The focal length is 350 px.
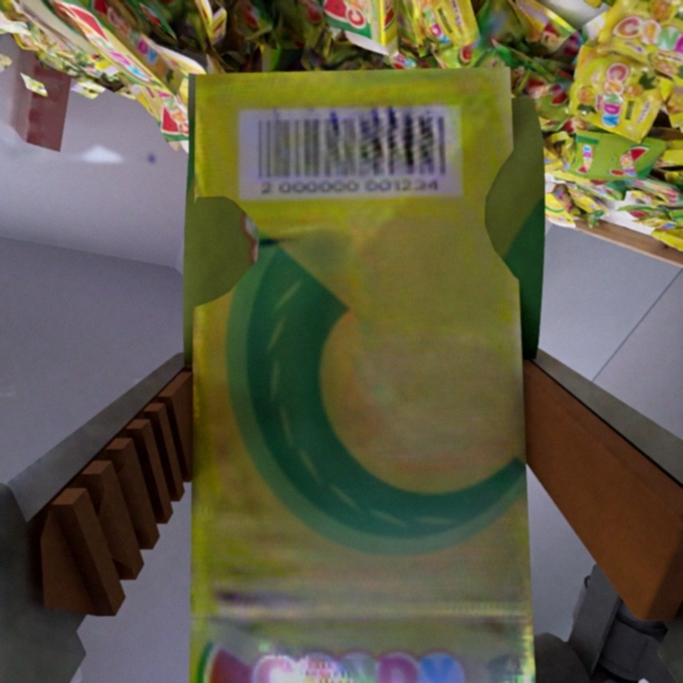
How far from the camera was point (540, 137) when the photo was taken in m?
0.060

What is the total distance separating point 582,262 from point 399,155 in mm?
1819

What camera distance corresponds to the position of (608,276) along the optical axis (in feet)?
4.808

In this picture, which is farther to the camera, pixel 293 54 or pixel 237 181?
pixel 293 54

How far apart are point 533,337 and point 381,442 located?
0.032m

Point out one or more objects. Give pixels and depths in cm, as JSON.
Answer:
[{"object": "green candy packet", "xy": [598, 153], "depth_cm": 29.2}]

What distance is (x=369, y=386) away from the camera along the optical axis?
58 millimetres

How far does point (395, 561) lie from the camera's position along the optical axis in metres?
0.057

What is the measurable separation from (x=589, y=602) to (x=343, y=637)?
19.05 inches

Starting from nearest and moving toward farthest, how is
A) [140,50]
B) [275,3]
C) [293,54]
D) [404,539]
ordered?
[404,539], [140,50], [275,3], [293,54]

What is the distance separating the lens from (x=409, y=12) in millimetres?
272

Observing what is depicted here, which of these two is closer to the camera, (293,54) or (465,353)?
(465,353)

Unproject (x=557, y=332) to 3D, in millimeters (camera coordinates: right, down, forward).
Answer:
(969, -42, 1580)

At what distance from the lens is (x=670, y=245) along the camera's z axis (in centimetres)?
47.0

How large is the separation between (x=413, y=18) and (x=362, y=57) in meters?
0.102

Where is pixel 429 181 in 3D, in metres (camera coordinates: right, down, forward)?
(0.015, -0.027, 0.060)

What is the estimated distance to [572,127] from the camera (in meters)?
0.299

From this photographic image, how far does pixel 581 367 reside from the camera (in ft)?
4.990
